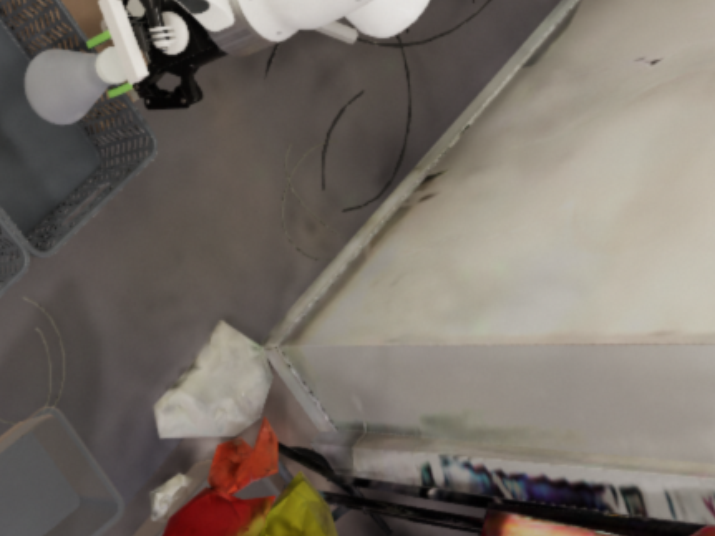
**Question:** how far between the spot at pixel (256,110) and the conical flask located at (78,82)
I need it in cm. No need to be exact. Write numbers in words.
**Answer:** One hundred fifty-four centimetres.

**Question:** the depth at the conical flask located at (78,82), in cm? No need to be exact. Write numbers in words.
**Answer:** One hundred sixteen centimetres.

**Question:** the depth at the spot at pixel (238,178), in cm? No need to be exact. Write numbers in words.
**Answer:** Two hundred sixty-four centimetres.

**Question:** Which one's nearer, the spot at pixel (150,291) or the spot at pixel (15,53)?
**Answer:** The spot at pixel (15,53).

